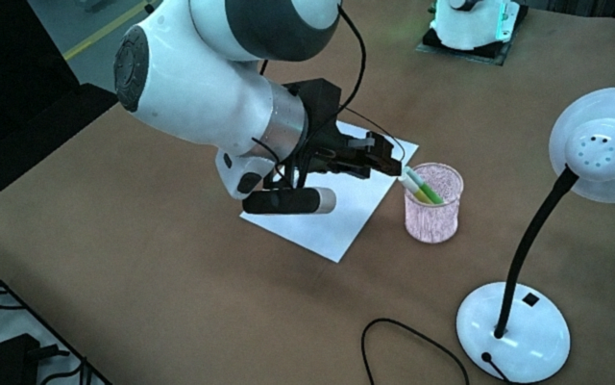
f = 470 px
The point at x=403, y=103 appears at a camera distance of 98.0 centimetres.
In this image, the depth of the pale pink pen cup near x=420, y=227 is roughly 72.4 centimetres.
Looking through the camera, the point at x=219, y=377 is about 65.8 centimetres away.
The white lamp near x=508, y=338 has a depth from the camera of 58.8 centimetres.
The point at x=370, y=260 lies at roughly 74.2 centimetres from the camera.
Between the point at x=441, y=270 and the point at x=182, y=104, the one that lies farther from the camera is the point at x=441, y=270.
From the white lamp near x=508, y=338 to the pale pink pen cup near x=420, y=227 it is 20.4 centimetres.
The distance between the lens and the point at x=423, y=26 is 116.1 centimetres.
